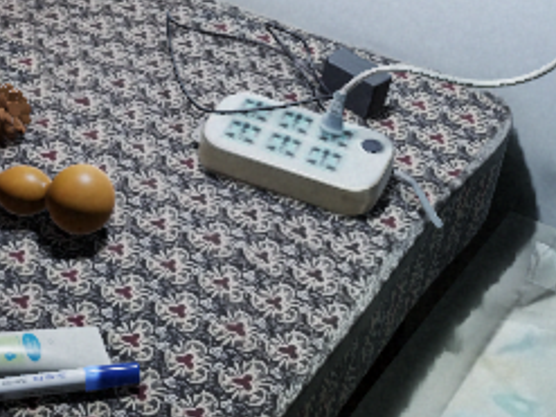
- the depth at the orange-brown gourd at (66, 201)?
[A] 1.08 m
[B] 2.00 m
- A
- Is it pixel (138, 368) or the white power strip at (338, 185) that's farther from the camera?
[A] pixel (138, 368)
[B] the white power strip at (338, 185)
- B
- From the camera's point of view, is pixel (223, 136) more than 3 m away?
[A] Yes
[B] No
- B
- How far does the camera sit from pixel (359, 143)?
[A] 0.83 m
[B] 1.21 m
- B
